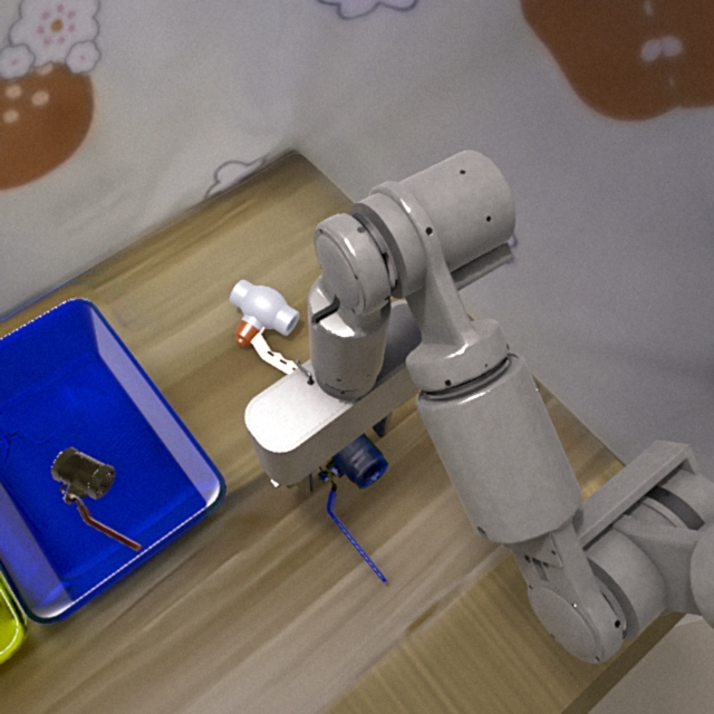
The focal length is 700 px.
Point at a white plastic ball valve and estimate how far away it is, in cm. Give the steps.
Pixel: (257, 305)
Endpoints: (254, 344), (283, 299)
Size in the image = sqrt((283 - 254)^2 + (344 - 299)^2) = 54 px
True size: about 5.7 cm
Depth = focal length * true size / size in the image = 700 * 5.7 / 54 = 73.9 cm
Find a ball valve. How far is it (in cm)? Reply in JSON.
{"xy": [76, 472], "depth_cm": 64.8}
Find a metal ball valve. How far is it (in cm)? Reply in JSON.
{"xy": [348, 463], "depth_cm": 66.2}
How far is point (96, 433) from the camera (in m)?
0.70
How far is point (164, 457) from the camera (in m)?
0.69
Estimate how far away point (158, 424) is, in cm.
67.4
